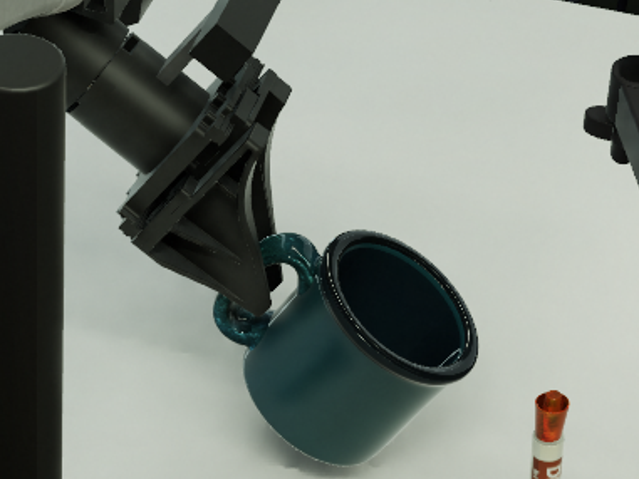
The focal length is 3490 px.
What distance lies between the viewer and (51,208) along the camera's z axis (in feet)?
2.920

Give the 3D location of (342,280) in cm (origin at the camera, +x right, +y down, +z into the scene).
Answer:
(1.3, 2.3, 195.8)

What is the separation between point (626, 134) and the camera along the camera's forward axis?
4.984ft

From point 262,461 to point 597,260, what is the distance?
0.279 metres

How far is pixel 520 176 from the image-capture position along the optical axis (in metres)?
2.188

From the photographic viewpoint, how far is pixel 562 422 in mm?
1844

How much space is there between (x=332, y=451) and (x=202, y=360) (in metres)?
0.140

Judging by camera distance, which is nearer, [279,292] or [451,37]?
[279,292]

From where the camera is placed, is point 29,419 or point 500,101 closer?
point 29,419

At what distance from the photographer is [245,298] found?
1.920 m

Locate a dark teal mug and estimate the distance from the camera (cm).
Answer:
(386,298), 197.0 cm

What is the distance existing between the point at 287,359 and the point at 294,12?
46.0cm

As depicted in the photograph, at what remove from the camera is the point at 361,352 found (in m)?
1.881

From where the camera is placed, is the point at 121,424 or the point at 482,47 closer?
the point at 121,424

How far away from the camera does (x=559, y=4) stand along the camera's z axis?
92.09 inches

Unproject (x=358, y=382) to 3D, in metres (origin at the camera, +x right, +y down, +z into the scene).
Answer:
(0.021, 0.078, 1.893)

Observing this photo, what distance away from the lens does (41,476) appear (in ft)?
3.102

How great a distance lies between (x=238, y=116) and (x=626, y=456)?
1.040ft
